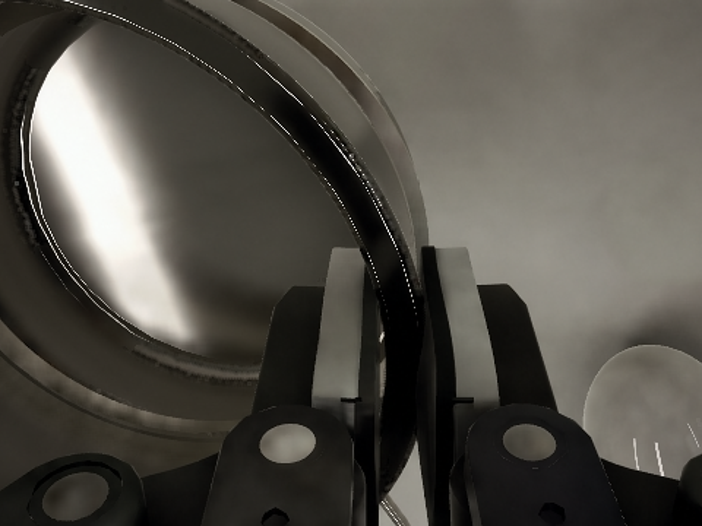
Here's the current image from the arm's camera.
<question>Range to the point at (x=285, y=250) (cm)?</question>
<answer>I'd say 14.7 cm.</answer>
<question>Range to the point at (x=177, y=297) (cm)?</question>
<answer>I'd say 15.8 cm.</answer>
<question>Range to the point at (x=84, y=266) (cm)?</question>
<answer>I'd say 16.0 cm.</answer>
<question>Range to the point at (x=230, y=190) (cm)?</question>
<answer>I'd say 14.3 cm.</answer>
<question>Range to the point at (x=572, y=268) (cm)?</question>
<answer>I'd say 19.8 cm.</answer>
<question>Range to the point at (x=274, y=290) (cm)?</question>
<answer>I'd say 15.2 cm.</answer>
